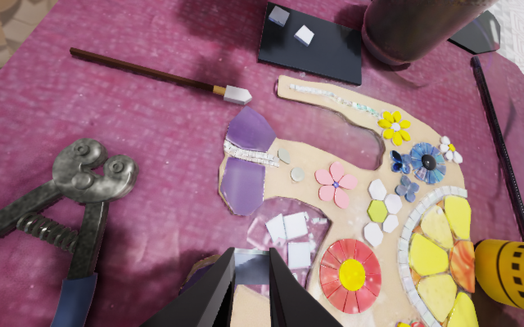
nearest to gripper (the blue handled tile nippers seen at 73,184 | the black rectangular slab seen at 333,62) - The blue handled tile nippers.
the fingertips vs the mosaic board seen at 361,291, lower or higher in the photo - Higher.
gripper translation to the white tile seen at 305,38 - 54 mm right, 139 mm up, 178 mm forward.
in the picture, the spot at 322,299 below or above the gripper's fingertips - Below.
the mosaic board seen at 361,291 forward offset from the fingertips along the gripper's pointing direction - 52 mm.
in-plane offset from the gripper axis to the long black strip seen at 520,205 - 309 mm right, 45 mm down.
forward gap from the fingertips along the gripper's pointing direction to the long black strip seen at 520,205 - 132 mm.
